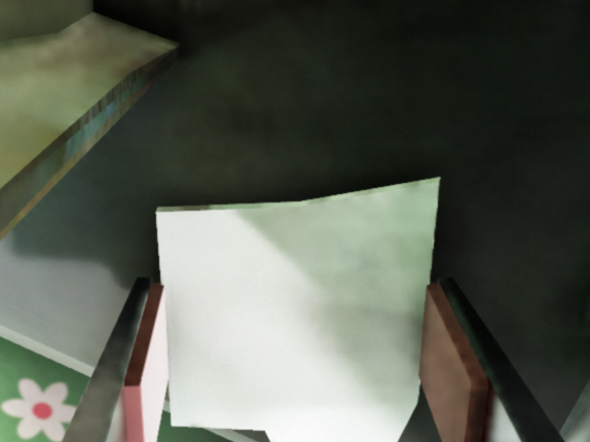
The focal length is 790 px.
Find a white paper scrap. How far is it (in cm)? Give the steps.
Pixel: (251, 355)
Endpoints: (166, 334), (423, 316)
Size in pixels = √((423 − 166)² + (334 − 316)²) = 258 px
Physical size ≈ 5.8 cm
Depth = focal length × physical size / size in pixels = 790 × 5.8 / 258 = 17.8 cm
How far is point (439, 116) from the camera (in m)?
0.18
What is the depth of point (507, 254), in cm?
19.4
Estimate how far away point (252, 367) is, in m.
0.18
